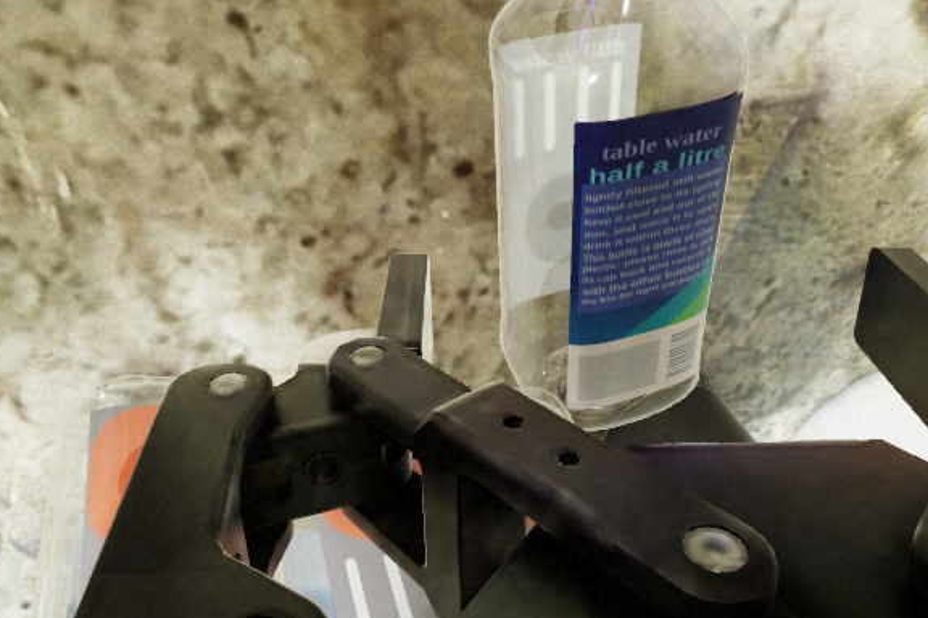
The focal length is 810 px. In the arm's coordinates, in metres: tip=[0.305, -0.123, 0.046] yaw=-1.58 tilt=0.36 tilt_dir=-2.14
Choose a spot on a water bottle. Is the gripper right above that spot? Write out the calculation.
Water bottle: pixel (646, 148)
Where the gripper would land: (546, 164)
Offset right in the image ~ 0.023 m
Offset up in the image ~ 0.005 m
Image right, in the arm's axes = (cos(yaw), sin(yaw)) = (cos(-1.58), sin(-1.58)) = (-0.009, -1.000)
Image up, in the arm's axes = (-sin(yaw), cos(yaw)) = (1.000, -0.009)
Move = offset right * image right + offset up * image up = 0.023 * (-0.009, -1.000) + 0.005 * (1.000, -0.009) = (0.005, -0.023) m
Target = tip + move = (0.305, -0.123) + (0.005, -0.023) = (0.310, -0.146) m
Distance to move = sqrt(0.005**2 + (-0.023)**2) = 0.024 m
Lined up (within 0.02 m)? 0.024 >= 0.02, so no
